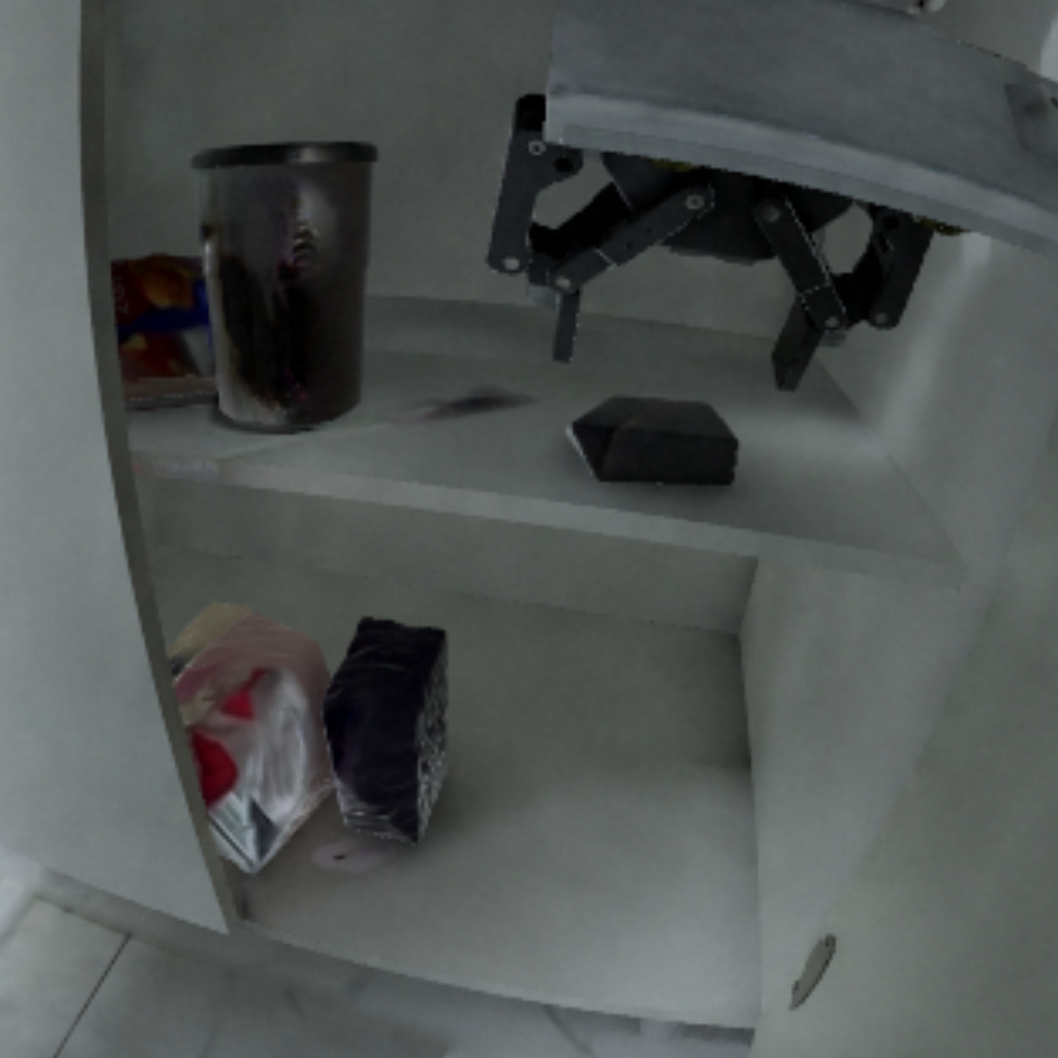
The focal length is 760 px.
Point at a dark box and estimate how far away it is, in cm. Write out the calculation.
Location: (672, 459)
Edges: (569, 435), (737, 445)
Span in the image = sqrt((737 - 569)^2 + (445 - 435)^2) = 168 px
Actual span ≈ 7.6 cm
Depth = focal length * actual span / span in the image = 760 * 7.6 / 168 = 34.4 cm
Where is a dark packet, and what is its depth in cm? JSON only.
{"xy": [395, 742], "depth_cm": 48.1}
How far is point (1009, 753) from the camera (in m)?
0.196
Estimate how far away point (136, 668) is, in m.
0.348
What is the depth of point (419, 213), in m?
0.664
